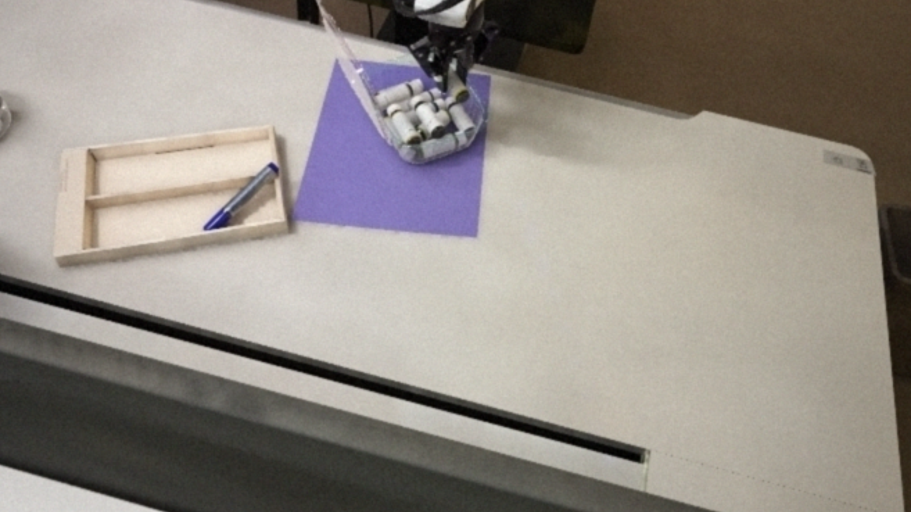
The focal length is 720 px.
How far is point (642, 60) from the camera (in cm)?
234.1
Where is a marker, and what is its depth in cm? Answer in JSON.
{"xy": [241, 200], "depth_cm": 98.0}
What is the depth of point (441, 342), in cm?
92.4
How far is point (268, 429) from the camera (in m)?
0.450
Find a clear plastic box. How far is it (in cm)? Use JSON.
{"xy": [480, 111], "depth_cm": 108.7}
